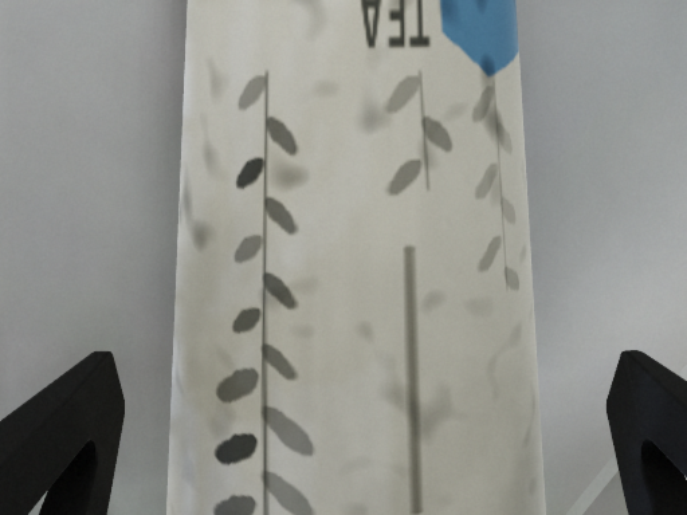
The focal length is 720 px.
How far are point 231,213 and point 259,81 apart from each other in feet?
0.07

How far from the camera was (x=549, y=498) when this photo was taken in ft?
0.85

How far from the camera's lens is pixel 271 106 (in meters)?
0.10

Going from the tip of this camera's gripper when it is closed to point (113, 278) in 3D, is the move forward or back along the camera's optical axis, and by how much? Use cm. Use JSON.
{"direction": "forward", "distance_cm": 3.2}

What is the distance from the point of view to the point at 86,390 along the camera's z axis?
0.353 feet

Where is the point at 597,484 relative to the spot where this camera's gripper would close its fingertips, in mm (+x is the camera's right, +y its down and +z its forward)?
(90, 63, 140)

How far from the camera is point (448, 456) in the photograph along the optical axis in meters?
0.11

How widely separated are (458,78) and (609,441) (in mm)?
198

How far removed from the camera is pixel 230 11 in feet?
0.32

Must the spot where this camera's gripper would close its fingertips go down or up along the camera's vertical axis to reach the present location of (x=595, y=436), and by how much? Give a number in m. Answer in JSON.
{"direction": "down", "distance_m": 0.042}

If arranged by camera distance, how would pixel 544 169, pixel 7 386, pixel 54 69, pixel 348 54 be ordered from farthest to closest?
pixel 544 169 → pixel 7 386 → pixel 54 69 → pixel 348 54

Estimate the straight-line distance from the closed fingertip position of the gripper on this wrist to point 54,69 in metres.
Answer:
0.08

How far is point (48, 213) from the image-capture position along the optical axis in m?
0.14

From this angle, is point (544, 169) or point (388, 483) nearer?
point (388, 483)

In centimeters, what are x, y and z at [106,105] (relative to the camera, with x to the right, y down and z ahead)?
(-4.5, -2.9, 13.7)

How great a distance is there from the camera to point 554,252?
19.8cm

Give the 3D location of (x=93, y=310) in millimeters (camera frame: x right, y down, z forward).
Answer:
(-55, 12, 158)

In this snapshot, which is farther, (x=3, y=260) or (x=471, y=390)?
(x=3, y=260)

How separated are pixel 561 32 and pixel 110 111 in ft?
0.33

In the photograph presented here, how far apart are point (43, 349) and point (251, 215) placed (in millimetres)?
82

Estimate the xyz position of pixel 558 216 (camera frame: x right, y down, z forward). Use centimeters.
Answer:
(5.8, -1.1, 19.2)

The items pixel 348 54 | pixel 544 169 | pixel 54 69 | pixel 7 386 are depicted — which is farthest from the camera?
pixel 544 169

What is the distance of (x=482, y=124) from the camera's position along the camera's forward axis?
10.2 cm

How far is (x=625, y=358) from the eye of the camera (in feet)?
0.39

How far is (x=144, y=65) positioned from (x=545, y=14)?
88mm

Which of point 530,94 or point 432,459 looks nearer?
point 432,459

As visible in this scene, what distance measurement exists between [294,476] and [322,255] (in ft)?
0.12
